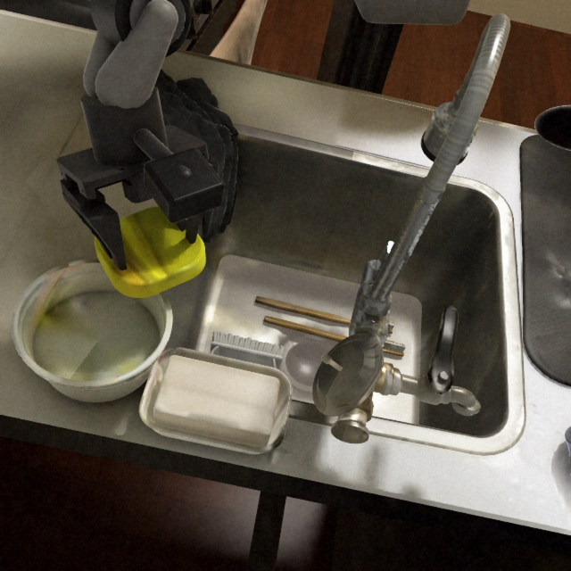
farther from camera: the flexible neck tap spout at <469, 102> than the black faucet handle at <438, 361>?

No

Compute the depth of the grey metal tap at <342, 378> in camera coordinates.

Close to 52.4 centimeters.

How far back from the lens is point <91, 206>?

That's 51.6 centimeters.

